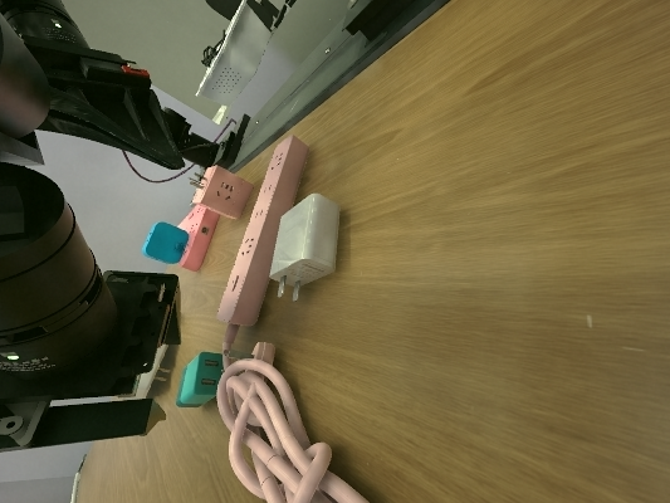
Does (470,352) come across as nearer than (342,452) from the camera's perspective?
Yes

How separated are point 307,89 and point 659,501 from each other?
18.67 inches

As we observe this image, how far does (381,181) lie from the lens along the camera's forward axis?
0.672ft

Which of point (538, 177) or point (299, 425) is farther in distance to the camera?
point (299, 425)

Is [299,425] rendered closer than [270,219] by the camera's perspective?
Yes

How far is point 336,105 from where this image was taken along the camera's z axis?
1.059 ft

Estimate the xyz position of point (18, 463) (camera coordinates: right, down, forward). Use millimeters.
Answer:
(-714, 481, 737)

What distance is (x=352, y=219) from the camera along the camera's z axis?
217mm

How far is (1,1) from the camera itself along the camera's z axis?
10.83 inches

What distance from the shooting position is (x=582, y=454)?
7.9 cm

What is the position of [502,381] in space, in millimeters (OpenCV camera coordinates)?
(61, 47, 102)

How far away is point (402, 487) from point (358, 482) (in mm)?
26

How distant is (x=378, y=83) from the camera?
261mm

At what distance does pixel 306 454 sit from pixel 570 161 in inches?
7.02

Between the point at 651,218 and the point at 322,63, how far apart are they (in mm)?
415

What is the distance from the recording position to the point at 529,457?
8.8 centimetres

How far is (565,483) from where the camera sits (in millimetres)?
80
